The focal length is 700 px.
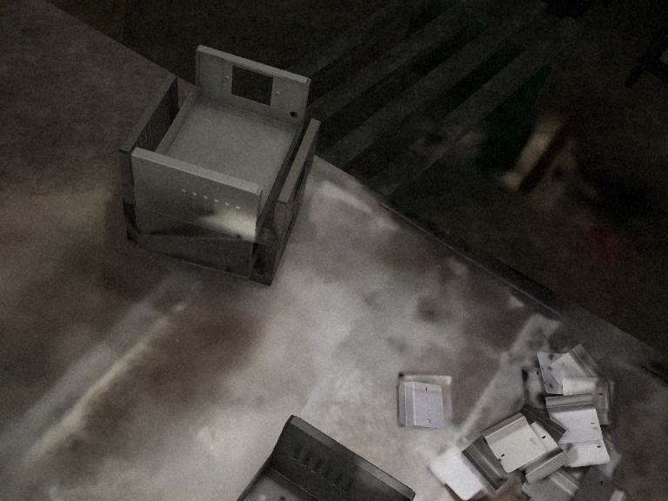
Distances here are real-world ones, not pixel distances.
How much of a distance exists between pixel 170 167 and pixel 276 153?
0.197 m

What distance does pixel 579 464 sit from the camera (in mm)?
881

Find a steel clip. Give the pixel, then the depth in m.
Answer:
(574, 416), 0.909 m

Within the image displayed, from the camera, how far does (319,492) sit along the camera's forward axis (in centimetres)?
77.5

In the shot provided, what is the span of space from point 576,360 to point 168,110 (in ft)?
2.156

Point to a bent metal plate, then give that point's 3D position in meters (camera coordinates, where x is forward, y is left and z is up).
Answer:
(520,449), at (0.878, -0.235, -0.250)

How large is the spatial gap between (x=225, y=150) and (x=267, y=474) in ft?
1.376

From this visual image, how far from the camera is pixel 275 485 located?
2.544ft

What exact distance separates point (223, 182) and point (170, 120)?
0.836 feet

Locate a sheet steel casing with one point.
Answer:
[212,136]

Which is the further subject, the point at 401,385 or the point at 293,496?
the point at 401,385

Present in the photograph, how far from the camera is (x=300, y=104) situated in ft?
3.092

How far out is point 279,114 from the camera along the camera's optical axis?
0.966m

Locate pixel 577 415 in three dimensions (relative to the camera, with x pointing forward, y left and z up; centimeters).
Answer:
(90.9, -31.7, -21.5)

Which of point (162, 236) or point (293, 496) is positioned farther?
point (162, 236)

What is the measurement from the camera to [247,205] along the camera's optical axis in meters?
0.798

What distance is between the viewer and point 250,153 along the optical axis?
0.935 meters

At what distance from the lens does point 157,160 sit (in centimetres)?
78.1

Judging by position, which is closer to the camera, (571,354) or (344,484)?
(344,484)

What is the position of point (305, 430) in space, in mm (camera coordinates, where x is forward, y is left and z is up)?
(728, 30, -189)
